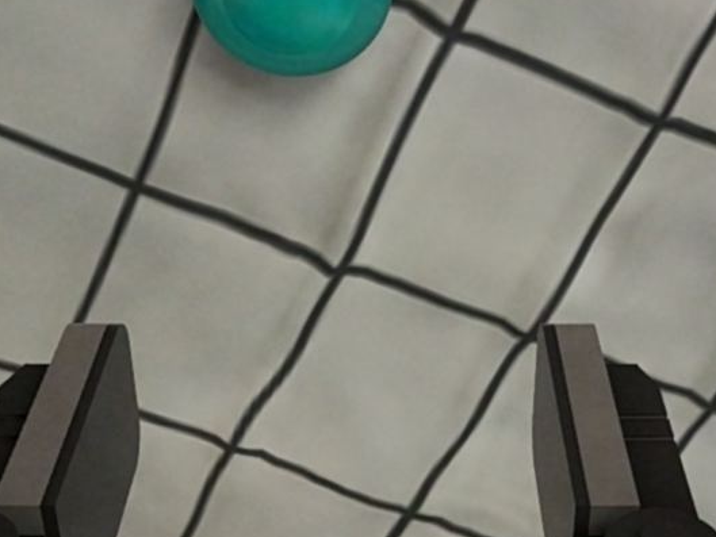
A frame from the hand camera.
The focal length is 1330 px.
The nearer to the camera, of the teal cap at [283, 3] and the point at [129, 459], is the point at [129, 459].
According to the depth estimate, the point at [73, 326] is 16.6 cm from the camera.
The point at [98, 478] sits 15.6 cm from the camera.
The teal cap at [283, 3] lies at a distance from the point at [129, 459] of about 7.1 cm.
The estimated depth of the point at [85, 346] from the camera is 16.2 cm.
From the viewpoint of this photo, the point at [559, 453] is 14.8 cm away.
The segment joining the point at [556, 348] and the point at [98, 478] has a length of 5.6 cm.
